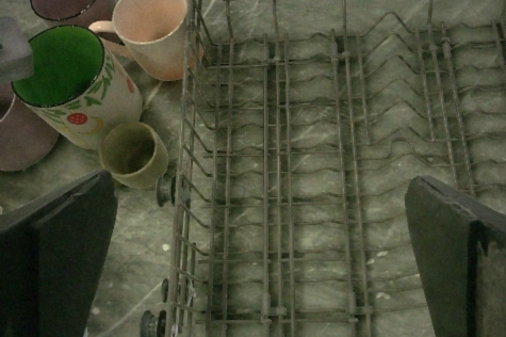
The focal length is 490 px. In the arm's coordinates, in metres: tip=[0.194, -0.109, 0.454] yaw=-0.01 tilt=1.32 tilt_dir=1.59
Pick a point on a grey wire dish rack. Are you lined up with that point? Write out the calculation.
Grey wire dish rack: pixel (179, 198)
Where the gripper would land if lowered straight down: (315, 301)
Offset right in the image: about -0.118 m
Offset up in the image: about 0.081 m
Image right, in the arm's axes = (cos(yaw), sin(yaw)) = (cos(-0.01), sin(-0.01)) = (1.000, -0.010)
Image up, in the arm's axes = (-sin(yaw), cos(yaw)) = (0.010, 1.000)
Move = offset right * image right + offset up * image up = -0.118 * (1.000, -0.010) + 0.081 * (0.010, 1.000) = (-0.117, 0.082) m
Goal = tip + move = (0.194, -0.109) + (-0.117, 0.082) = (0.077, -0.027) m
Distance to move = sqrt((-0.117)^2 + 0.082^2) = 0.143 m
Lined up (within 0.02 m)? 0.143 >= 0.02, so no
